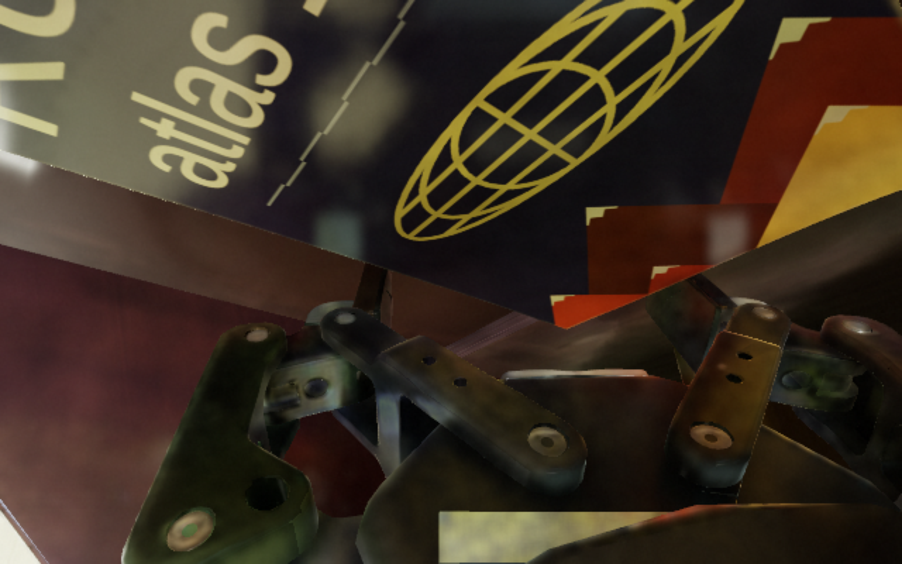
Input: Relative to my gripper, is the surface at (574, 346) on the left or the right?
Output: Right
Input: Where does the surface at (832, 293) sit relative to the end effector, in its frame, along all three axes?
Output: 13.9 centimetres right, then 2.4 centimetres down, then 1.8 centimetres forward
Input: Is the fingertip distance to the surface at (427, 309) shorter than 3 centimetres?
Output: No
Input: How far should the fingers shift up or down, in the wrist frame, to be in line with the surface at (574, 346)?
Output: 6.7 centimetres down
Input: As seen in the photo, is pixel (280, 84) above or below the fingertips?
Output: Above
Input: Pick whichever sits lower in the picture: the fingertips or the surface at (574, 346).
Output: The surface at (574, 346)
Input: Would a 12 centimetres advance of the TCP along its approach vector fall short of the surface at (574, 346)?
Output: No
